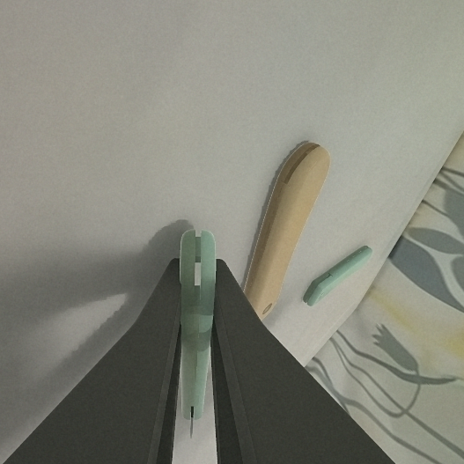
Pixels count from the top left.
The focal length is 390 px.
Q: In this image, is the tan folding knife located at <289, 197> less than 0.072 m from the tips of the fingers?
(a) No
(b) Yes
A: b
